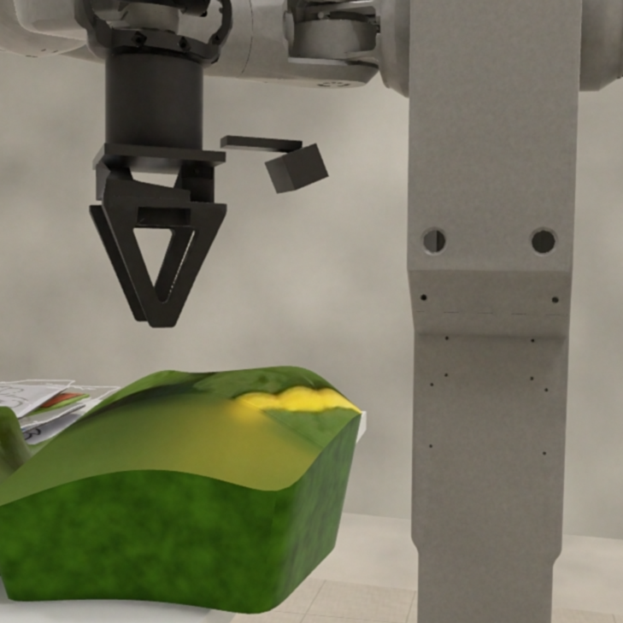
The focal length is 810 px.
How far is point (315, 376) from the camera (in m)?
0.37
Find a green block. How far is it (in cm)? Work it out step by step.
Location: (82, 514)
Opposite edges: (11, 475), (346, 494)
Apparent size = √((346 − 11)² + (494 − 475)²) = 336 px
Real size ≈ 13.2 cm
Depth = focal length × real size ÷ apparent size = 810 × 13.2 ÷ 336 = 31.8 cm
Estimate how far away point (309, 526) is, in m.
0.31
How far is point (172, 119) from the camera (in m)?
0.46
